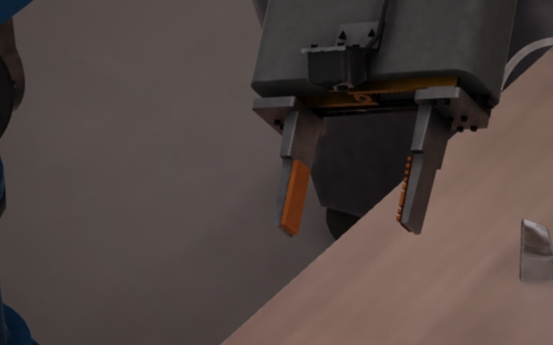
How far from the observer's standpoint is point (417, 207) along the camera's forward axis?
4.478ft

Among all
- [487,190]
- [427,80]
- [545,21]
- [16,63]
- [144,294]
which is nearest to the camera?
[427,80]

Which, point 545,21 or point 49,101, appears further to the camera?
point 49,101

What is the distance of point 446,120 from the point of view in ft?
4.556

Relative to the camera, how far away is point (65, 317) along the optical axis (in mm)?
2952

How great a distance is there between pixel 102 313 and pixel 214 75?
49.8cm

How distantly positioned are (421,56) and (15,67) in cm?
41.1

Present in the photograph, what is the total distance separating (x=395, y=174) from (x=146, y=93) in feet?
1.790

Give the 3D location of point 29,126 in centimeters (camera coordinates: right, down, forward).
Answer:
(-30.8, -5.7, 326.8)

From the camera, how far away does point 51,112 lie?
10.803 ft

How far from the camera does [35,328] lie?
2.938 m

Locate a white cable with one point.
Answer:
[508,69]

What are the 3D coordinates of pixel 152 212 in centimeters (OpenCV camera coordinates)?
(-14.7, 4.8, 310.8)

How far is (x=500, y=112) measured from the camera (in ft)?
6.291

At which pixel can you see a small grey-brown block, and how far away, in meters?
(537, 267), 1.741 meters

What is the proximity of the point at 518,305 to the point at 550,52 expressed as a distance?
1.021 ft

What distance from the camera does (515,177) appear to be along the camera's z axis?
6.069 ft

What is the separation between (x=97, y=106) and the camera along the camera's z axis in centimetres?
329.9

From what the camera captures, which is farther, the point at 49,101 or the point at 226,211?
the point at 49,101
